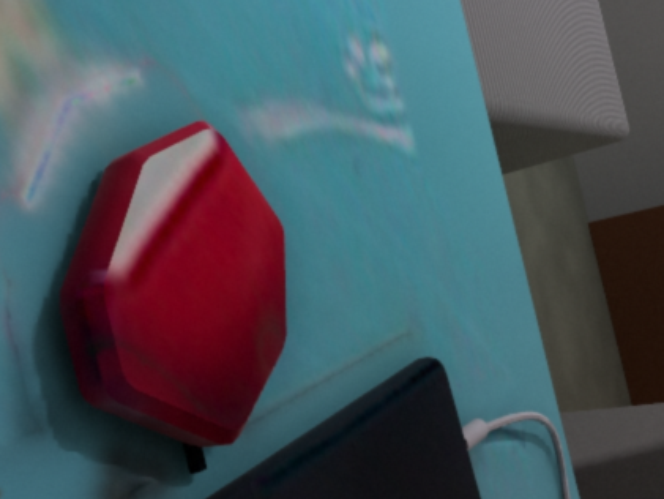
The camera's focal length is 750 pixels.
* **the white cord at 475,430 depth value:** 0.289m.
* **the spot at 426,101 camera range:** 0.335m.
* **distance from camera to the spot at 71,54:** 0.182m.
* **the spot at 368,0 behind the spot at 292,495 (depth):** 0.114m.
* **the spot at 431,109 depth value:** 0.337m.
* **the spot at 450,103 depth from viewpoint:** 0.355m.
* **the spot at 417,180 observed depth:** 0.311m.
